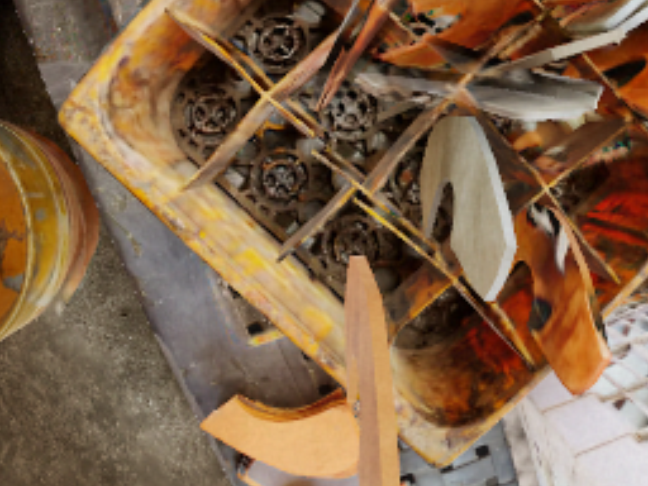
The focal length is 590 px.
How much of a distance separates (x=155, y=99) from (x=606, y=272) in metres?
0.290

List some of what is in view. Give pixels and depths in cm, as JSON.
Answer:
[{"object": "white slatted basket", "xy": [613, 477], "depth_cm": 21.4}, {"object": "yellow round container", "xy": [16, 224], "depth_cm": 60.0}]

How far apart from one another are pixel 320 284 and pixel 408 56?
164mm

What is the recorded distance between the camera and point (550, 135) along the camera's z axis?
0.402 metres

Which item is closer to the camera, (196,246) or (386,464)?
(386,464)

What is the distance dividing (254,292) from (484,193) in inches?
4.82

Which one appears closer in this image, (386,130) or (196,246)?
(196,246)

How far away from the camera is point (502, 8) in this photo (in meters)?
0.318

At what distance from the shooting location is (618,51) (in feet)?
0.892

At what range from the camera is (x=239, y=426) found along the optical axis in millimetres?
367

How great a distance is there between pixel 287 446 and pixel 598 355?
219 millimetres

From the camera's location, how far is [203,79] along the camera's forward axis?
393mm

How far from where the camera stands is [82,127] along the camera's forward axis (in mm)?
280

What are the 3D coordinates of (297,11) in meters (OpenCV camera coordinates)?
(-0.017, -0.160, 0.387)

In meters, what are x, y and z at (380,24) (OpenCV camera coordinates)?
(0.023, -0.090, 0.231)

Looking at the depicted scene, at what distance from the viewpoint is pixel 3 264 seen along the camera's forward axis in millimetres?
606

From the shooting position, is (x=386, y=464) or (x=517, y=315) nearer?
(x=386, y=464)

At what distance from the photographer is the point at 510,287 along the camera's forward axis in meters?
0.404
